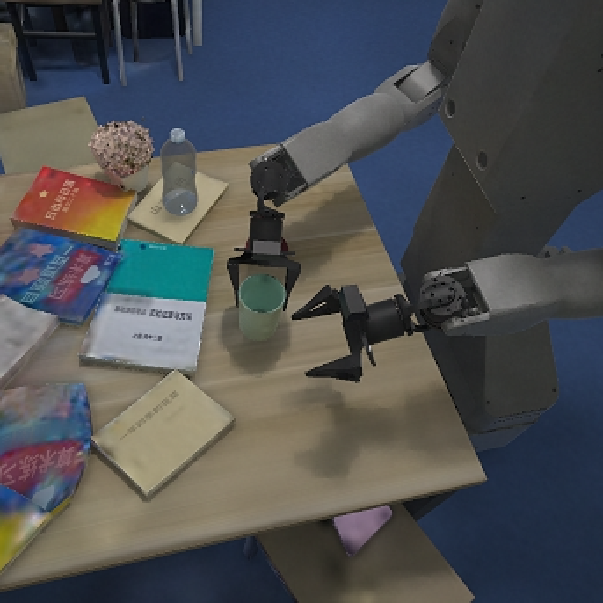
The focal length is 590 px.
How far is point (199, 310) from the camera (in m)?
1.11
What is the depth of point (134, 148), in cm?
119.0
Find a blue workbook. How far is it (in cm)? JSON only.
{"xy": [46, 273], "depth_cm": 112.4}
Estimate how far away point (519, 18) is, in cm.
77.7
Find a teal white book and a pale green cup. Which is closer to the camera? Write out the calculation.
Teal white book: pixel (145, 271), depth ≈ 115.8 cm
Pale green cup: pixel (255, 324), depth ≈ 99.8 cm
Comparison: 99.8 < 115.8
Closer to the camera: pale green cup
